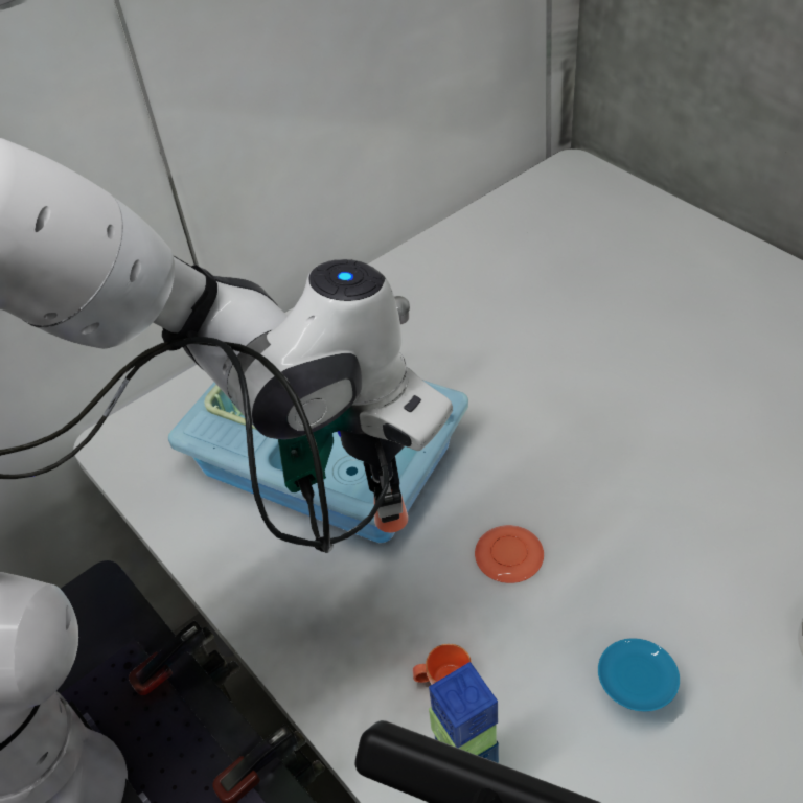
In terms of distance to the camera, which is greater: the dark blue block at column 471, row 697 or the blue toy sink at column 186, row 437? Return JSON.
=> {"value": "blue toy sink"}
Tell me how wide the blue dish at column 623, row 664 is. [m] Roughly is fine. Return JSON.
=> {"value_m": 0.1}
teleop here, will the orange plate at column 501, row 560 fit between the pads at 0.05 meters open? Return JSON.
=> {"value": false}
need distance the blue dish at column 623, row 664 to the orange plate at column 501, row 560
[m] Roughly is fine. Return JSON.
=> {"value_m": 0.2}
What's the camera depth reading for the blue dish at column 623, row 664, in m? Roughly is fine. Return JSON.
=> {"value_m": 1.2}
